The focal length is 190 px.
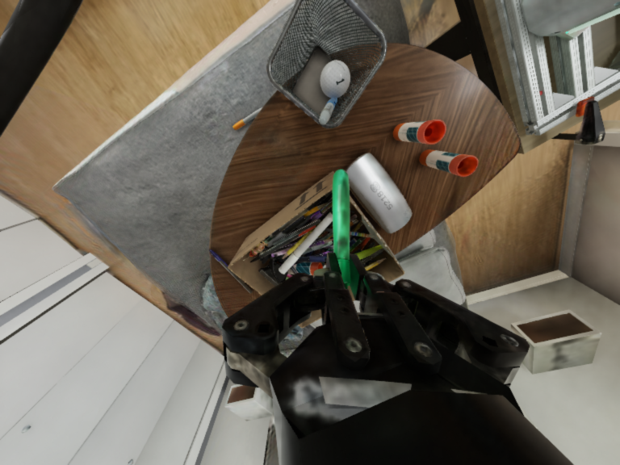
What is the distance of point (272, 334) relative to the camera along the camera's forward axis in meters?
0.08

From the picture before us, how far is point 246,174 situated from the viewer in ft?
1.19

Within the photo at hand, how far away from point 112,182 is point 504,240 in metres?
2.51

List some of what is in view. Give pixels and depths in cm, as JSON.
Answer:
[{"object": "silver case", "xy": [377, 203], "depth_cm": 35.0}, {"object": "glue stick", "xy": [418, 133], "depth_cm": 24.8}, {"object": "pen holder", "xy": [315, 95], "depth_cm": 30.4}, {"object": "green marker", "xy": [339, 228], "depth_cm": 17.2}]

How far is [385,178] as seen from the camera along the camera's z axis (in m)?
0.34

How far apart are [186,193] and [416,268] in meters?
1.02

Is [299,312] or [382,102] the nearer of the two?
[299,312]

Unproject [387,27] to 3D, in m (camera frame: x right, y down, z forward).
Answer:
(0.250, -0.667, 0.627)

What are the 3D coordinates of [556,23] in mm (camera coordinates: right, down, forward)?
(456, -386, 357)

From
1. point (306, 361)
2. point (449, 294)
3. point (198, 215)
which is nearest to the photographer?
point (306, 361)

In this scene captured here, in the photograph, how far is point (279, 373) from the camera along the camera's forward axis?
6.7cm

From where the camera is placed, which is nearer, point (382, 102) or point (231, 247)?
point (382, 102)

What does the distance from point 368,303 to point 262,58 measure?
2.830ft

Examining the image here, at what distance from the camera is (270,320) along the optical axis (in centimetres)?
8.4

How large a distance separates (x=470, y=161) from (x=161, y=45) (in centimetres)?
151.2

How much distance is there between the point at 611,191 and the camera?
1113mm

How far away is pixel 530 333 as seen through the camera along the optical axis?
3.802 feet

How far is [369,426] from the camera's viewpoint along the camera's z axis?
0.124 ft
